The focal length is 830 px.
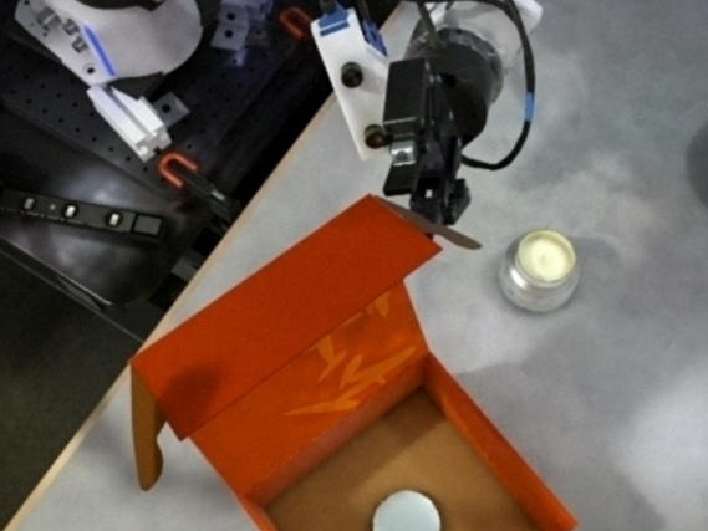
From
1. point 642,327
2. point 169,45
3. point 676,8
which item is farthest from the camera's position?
point 676,8

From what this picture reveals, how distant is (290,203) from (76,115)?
281mm

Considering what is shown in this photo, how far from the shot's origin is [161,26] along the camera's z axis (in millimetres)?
919

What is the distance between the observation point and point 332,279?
56.8 centimetres

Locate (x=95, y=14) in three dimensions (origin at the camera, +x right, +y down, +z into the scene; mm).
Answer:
(-272, -264, 881)

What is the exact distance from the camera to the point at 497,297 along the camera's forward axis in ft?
2.898

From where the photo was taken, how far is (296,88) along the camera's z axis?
102.4 centimetres

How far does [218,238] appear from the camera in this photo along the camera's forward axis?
3.688ft

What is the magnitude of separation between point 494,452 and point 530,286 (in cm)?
17.7

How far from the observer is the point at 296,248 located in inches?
23.72

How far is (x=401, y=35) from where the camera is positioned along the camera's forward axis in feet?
3.353

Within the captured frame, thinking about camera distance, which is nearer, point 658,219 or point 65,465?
point 65,465

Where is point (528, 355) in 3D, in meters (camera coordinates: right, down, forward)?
(0.180, 0.092, 0.858)

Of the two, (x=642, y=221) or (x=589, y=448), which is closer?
(x=589, y=448)

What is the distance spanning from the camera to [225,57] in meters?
1.013

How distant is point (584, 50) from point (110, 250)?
1.994 feet

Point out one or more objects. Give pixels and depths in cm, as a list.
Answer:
- silver candle lid (393, 530): 77.7 cm
- orange cardboard box (349, 397): 72.7 cm
- long black bar (95, 215): 94.2 cm
- silver candle jar (533, 265): 84.9 cm

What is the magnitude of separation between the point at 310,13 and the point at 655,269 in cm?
51.4
